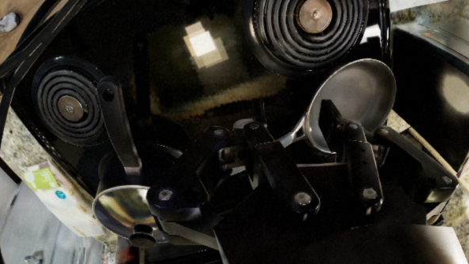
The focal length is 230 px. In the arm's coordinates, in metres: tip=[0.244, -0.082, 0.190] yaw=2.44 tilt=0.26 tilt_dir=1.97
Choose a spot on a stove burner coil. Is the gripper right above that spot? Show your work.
Stove burner coil: pixel (318, 14)
Spot straight below the gripper: (238, 35)
Gap right in the picture ≈ 0.130 m
Gap up in the picture ≈ 0.035 m
Picture right, in the arm's axes = (cos(yaw), sin(yaw)) = (cos(2.44), sin(2.44)) = (-0.764, 0.645)
Picture up, in the arm's axes = (-sin(yaw), cos(yaw)) = (-0.645, -0.764)
Move = gap right · picture right + gap up · picture up = 0.130 · (-0.764, 0.645) + 0.035 · (-0.645, -0.764) = (-0.122, 0.057) m
Goal = tip + move = (0.244, -0.082) + (-0.122, 0.057) = (0.122, -0.025) m
Length of the move = √((-0.122)² + 0.057²) = 0.135 m
Lined up (within 0.02 m)? 0.135 ≥ 0.02, so no
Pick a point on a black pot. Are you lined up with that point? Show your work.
Black pot: pixel (117, 173)
Spot straight below the gripper: (238, 35)
Gap right in the picture ≈ -0.231 m
Gap up in the picture ≈ -0.186 m
Picture right, in the arm's axes = (cos(yaw), sin(yaw)) = (cos(2.44), sin(2.44)) = (-0.764, 0.645)
Picture up, in the arm's axes = (-sin(yaw), cos(yaw)) = (-0.645, -0.764)
Move = gap right · picture right + gap up · picture up = -0.231 · (-0.764, 0.645) + (-0.186) · (-0.645, -0.764) = (0.296, -0.007) m
Goal = tip + move = (0.244, -0.082) + (0.296, -0.007) = (0.540, -0.089) m
Length of the move = √(0.296² + (-0.007)²) = 0.296 m
Lined up (within 0.02 m)? 0.296 ≥ 0.02, so no
